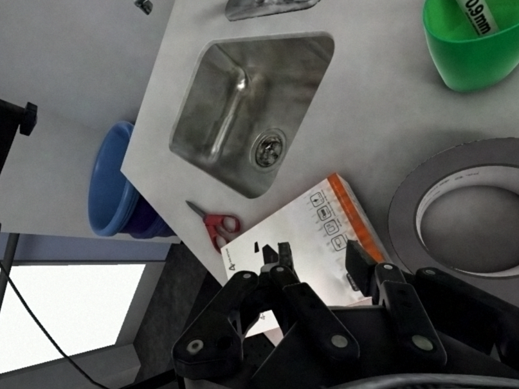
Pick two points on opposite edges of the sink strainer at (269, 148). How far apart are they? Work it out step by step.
Real size ≈ 8.0 cm
Edges: (261, 165), (276, 136)
Apparent size = sqrt((276 - 261)^2 + (165 - 136)^2) = 33 px
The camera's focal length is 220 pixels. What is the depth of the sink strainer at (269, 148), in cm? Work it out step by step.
Distance from the camera = focal length * real size / apparent size = 220 * 8.0 / 33 = 53.3 cm
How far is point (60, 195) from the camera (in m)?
1.159
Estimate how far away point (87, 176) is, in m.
1.200
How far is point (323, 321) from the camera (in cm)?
7.9
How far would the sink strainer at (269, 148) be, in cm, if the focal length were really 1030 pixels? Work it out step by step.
Distance from the camera = focal length * real size / apparent size = 1030 * 8.0 / 33 = 249.7 cm
